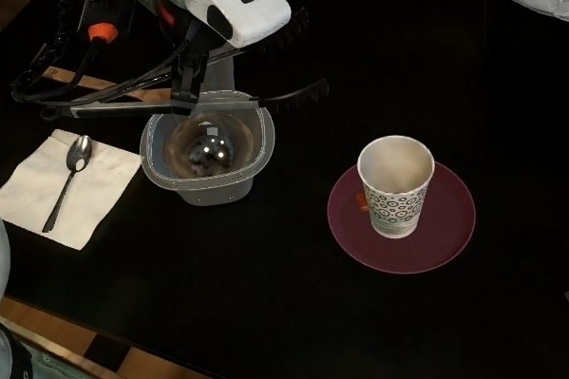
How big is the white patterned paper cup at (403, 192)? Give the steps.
Physical span ≈ 12.9 cm
Opposite edges: (388, 135), (413, 231)
Span in pixels = √((413 - 388)² + (231 - 135)²) = 99 px
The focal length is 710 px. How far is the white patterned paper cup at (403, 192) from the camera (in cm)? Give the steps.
Depth = focal length × physical span / span in pixels = 710 × 12.9 / 99 = 92.5 cm
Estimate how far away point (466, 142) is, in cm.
99.0
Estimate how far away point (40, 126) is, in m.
1.092
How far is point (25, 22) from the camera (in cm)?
126.0
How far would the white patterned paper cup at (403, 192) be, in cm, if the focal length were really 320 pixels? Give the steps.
Depth = focal length × physical span / span in pixels = 320 × 12.9 / 99 = 41.7 cm
